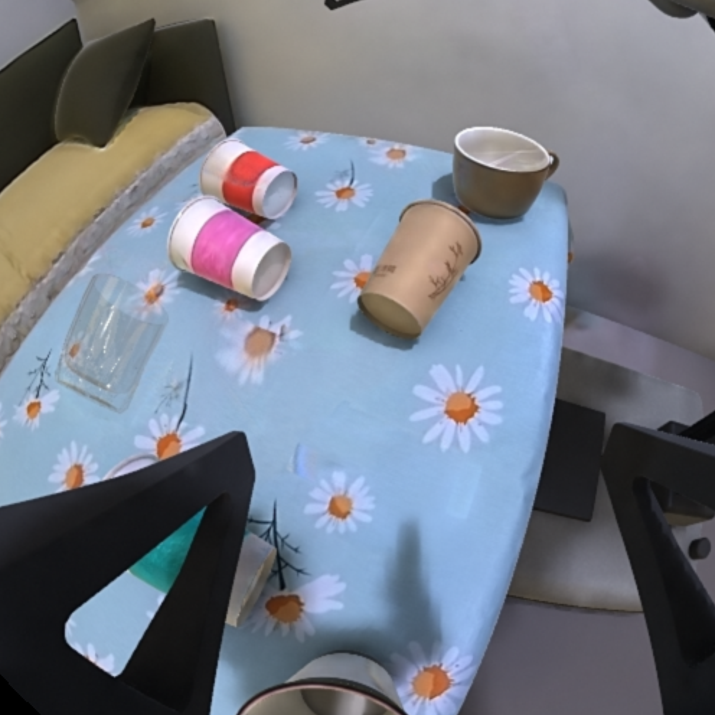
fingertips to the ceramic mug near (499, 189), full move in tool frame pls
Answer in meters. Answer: Go 0.095 m right, 0.069 m up and 0.283 m forward.
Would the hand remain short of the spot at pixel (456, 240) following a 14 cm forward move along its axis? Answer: Yes.
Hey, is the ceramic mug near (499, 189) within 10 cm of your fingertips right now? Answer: No.
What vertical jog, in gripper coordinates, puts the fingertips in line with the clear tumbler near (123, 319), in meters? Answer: Move the gripper 0.014 m down.
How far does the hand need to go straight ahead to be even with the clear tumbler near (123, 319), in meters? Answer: About 0.138 m along the axis.
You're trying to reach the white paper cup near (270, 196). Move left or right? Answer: For the white paper cup near (270, 196), it's left.
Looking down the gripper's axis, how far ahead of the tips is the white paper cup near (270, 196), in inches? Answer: Estimated 11.8 in.
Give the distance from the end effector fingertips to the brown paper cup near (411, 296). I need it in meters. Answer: 0.167 m.
